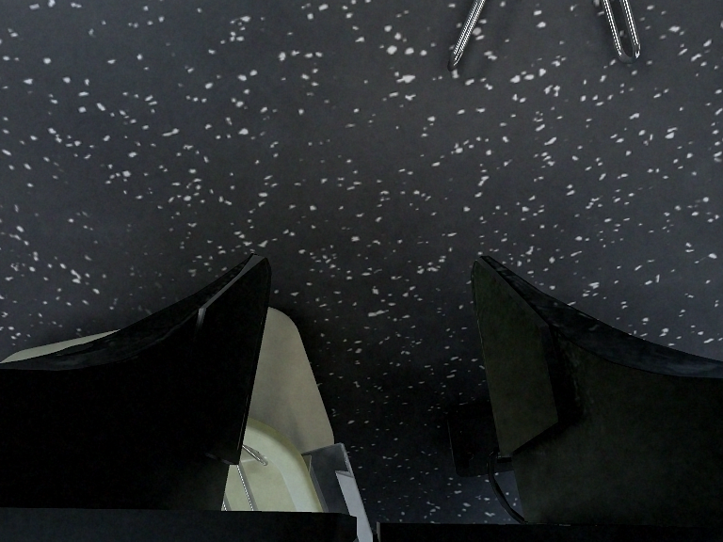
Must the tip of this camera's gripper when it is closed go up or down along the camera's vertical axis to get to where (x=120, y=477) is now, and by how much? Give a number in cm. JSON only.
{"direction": "down", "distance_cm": 4.1}

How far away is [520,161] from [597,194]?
0.204 feet

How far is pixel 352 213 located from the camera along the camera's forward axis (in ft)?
0.962

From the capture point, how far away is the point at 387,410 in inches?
14.57

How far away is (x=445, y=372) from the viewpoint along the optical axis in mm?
353

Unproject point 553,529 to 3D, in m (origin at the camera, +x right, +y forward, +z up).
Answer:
(0.033, 0.071, -0.044)

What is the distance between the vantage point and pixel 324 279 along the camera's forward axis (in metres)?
0.315

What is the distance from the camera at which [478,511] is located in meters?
0.429

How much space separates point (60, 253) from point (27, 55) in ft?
0.427

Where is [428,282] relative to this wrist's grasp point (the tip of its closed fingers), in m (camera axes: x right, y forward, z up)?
(0.049, 0.174, -0.015)

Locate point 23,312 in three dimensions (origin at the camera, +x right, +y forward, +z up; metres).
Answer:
(-0.263, 0.323, -0.033)

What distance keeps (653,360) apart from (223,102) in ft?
0.871

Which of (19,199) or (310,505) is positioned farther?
(19,199)

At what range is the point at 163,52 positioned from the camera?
0.249 metres

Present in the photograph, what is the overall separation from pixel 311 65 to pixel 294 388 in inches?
7.84

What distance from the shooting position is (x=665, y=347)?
75 mm

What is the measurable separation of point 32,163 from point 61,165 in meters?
0.019

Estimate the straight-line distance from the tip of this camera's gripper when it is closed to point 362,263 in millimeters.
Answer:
166

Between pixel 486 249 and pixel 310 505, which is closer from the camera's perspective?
pixel 310 505

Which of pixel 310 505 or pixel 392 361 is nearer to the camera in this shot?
pixel 310 505

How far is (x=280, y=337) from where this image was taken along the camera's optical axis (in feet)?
0.913

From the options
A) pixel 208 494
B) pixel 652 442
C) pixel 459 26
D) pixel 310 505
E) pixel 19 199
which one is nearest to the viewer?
pixel 652 442

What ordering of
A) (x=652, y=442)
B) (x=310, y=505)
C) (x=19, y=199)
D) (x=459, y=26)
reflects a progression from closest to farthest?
(x=652, y=442), (x=310, y=505), (x=459, y=26), (x=19, y=199)

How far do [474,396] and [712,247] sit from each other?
0.213 meters

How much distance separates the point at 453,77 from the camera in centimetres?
25.8

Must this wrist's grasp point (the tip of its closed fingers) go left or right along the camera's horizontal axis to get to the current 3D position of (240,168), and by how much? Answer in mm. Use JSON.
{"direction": "left", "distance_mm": 84}

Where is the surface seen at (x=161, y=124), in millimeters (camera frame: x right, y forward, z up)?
(-128, 267, 94)
